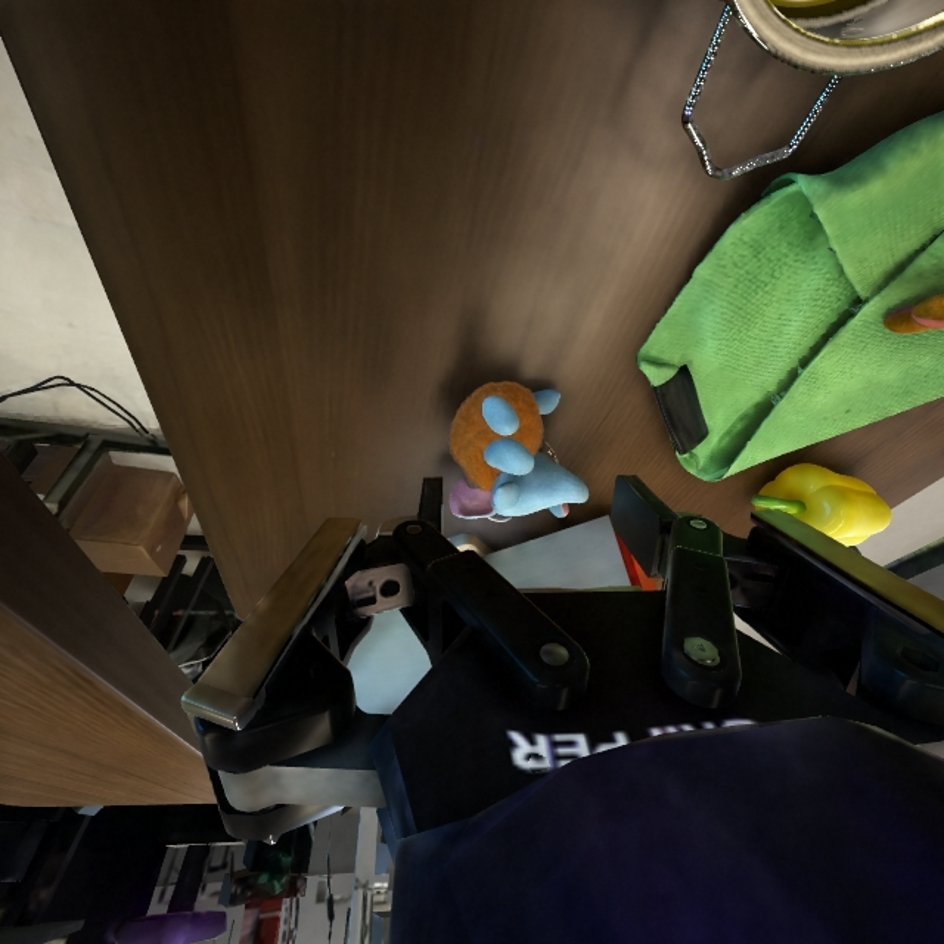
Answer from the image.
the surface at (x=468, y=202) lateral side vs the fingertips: left
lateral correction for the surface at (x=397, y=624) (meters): left by 0.07
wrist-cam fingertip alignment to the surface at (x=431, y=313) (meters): left by 0.04, up by 0.07
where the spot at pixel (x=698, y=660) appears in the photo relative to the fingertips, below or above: below
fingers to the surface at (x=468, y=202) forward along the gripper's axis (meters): 0.01
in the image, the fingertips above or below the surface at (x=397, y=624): above
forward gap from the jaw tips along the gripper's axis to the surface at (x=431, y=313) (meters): 0.03
